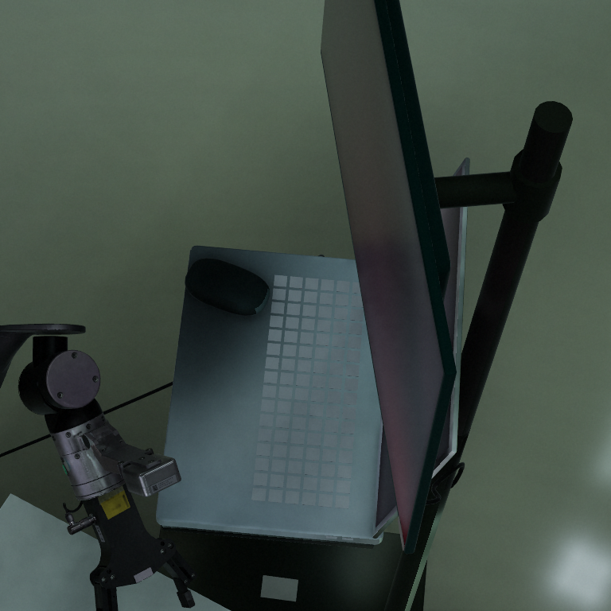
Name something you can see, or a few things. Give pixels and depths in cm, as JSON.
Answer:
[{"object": "black mouse", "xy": [216, 292], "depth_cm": 228.5}]

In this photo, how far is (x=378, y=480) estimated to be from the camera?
218.8cm

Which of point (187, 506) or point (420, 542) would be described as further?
point (420, 542)

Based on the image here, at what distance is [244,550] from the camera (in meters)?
2.98

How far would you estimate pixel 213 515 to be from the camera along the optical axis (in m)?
2.17

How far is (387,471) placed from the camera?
85.09 inches

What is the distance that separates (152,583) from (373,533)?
0.910ft

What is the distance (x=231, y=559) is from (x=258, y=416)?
781mm

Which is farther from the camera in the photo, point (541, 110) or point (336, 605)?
point (336, 605)

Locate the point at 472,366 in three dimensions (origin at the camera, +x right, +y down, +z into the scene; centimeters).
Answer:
(18.1, 6.6, 214.3)

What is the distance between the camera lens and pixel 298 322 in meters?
2.30

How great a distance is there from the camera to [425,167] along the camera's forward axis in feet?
5.69

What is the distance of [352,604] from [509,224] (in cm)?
117.2

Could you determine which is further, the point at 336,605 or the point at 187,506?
the point at 336,605

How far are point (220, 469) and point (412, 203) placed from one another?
0.66m

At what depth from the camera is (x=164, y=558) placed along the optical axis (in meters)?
2.00

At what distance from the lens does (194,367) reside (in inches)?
89.04

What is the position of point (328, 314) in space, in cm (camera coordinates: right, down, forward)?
(2.7, 1.1, 230.4)
